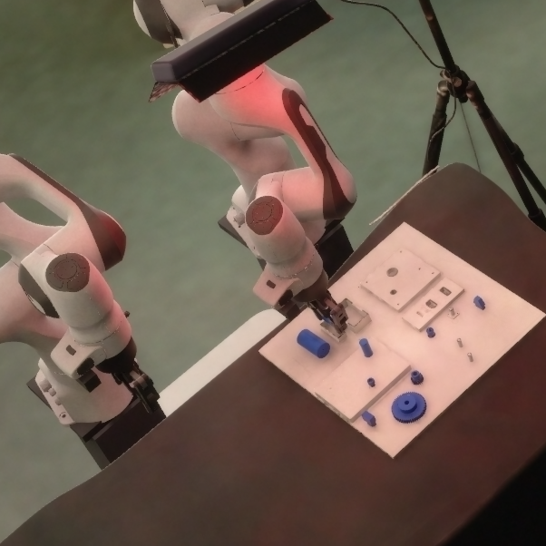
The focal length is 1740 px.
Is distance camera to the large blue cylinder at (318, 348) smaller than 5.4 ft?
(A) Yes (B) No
B
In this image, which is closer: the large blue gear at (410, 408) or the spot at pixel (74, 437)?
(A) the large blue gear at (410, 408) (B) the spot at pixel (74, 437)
A
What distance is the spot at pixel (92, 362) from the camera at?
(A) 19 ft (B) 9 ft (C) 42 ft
B
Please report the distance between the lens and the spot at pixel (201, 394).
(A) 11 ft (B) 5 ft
A
